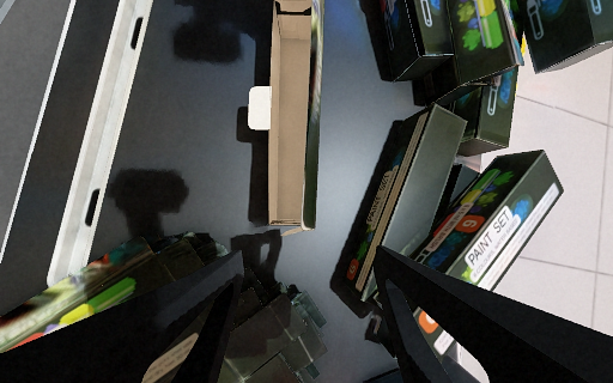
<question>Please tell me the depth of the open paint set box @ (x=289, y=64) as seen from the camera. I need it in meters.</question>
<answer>approx. 0.21 meters</answer>
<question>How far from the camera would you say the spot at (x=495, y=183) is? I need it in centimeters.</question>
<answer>approx. 18 centimeters</answer>
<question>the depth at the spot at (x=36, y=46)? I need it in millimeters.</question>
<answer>approx. 216 millimeters</answer>
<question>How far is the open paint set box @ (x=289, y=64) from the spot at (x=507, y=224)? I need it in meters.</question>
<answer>approx. 0.22 meters</answer>
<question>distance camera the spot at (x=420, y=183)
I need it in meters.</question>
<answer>approx. 0.18 meters</answer>
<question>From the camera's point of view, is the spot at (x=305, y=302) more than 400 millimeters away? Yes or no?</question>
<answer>no</answer>
